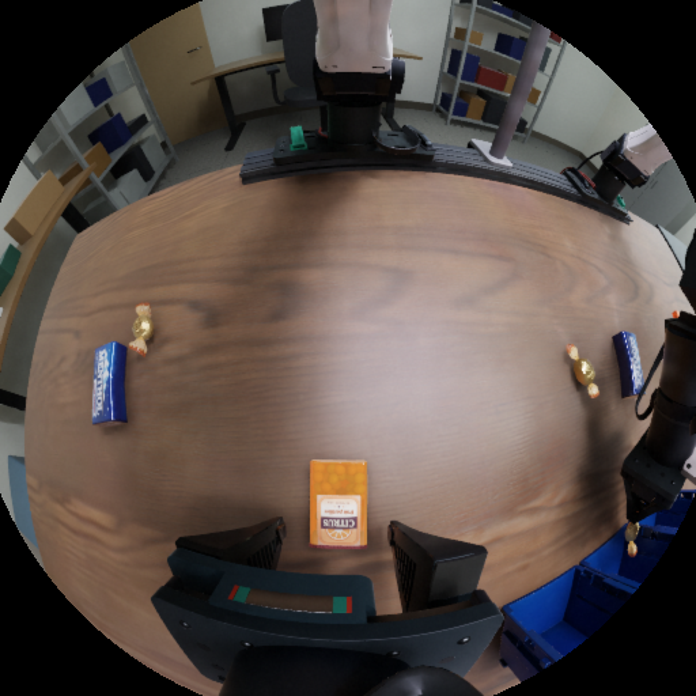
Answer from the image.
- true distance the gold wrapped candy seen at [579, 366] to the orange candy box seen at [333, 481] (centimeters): 23.9
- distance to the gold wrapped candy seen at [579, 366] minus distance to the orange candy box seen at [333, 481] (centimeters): 2.5
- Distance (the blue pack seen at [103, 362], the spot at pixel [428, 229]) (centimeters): 34.9
